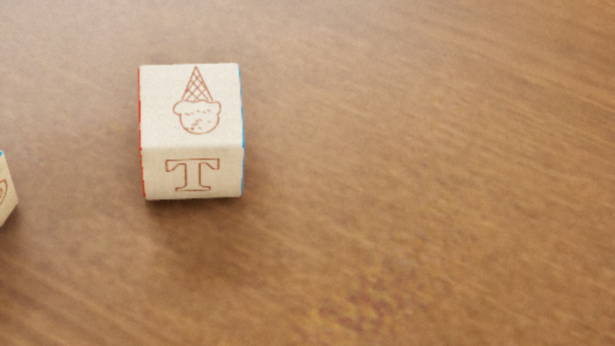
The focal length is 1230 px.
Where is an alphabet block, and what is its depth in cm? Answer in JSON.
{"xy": [180, 157], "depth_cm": 35.4}
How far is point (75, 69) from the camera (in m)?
0.398
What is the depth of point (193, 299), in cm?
35.9
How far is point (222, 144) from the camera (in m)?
0.352
